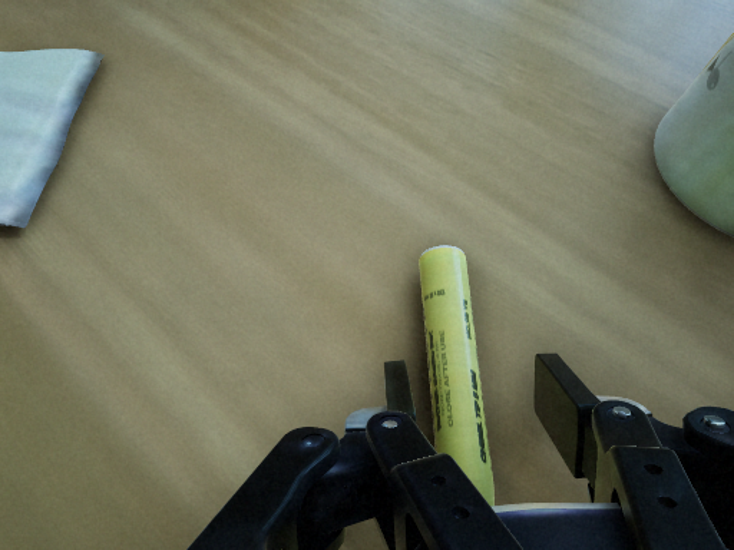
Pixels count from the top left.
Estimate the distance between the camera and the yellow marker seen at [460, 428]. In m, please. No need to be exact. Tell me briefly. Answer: 0.16 metres.
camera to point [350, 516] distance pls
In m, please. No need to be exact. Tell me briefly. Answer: It's 0.12 metres away.
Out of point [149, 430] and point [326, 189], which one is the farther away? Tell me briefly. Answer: Point [326, 189] sits farther back.
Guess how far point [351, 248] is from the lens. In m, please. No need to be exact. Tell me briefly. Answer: It's about 0.22 metres away.
